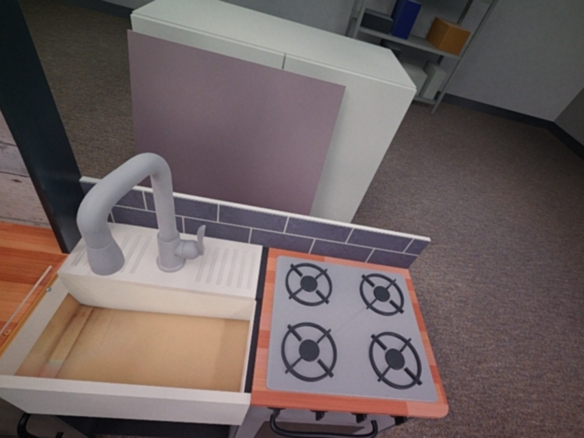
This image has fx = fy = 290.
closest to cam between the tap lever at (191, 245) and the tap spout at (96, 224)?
The tap spout is in front.
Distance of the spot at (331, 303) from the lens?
I'd say 54.3 cm.
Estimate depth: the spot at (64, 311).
Looks like 52.2 cm.
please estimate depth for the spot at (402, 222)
Approximately 160.3 cm.
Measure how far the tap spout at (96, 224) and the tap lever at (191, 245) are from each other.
About 20.3 cm apart.
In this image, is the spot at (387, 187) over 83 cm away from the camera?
yes
